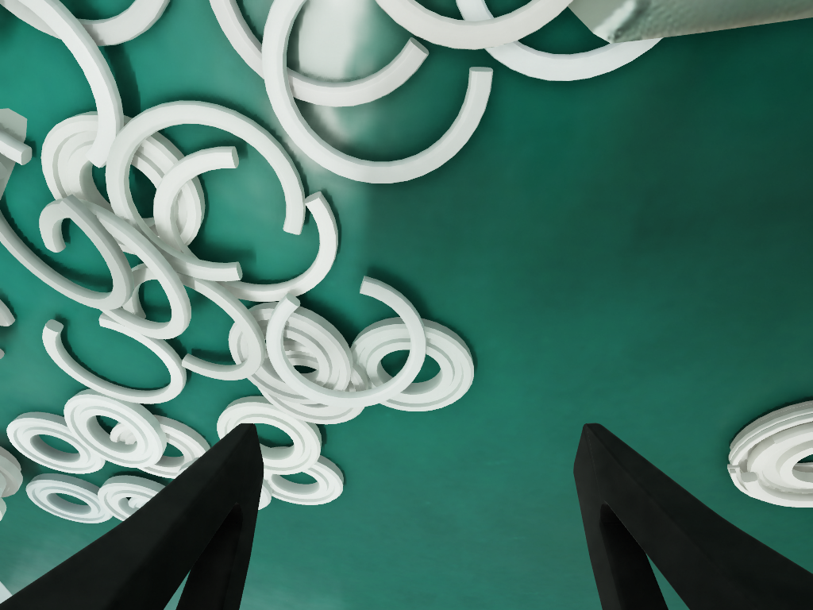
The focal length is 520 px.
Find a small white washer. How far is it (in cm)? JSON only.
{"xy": [90, 434], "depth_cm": 21.1}
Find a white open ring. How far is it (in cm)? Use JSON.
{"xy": [287, 367], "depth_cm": 16.0}
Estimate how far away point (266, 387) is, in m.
0.18
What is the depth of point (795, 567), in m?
0.06
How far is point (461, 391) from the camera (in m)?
0.17
